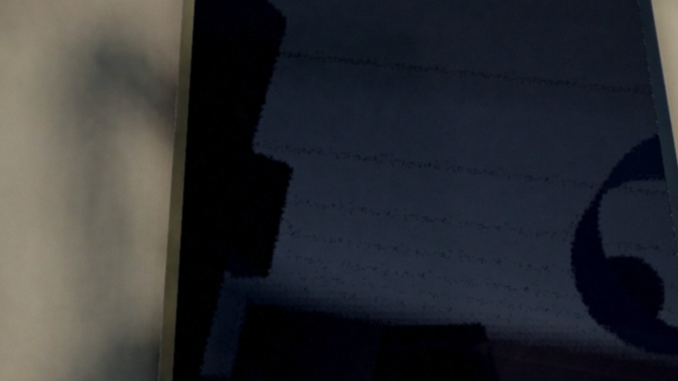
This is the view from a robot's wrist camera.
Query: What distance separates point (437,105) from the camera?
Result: 10.3 centimeters.
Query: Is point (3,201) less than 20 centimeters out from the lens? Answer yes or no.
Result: Yes.
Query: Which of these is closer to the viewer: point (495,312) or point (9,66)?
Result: Point (495,312).
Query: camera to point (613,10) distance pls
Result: 10.4 centimeters.
